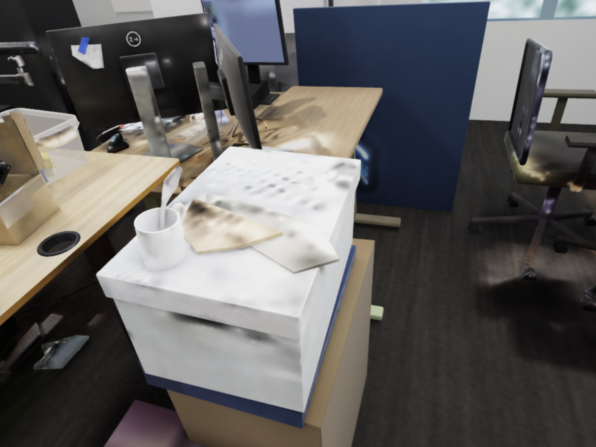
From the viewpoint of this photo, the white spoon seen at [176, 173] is 0.63 m away.
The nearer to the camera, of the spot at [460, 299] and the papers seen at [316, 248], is the papers seen at [316, 248].
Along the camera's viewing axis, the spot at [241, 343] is 0.63 m out.
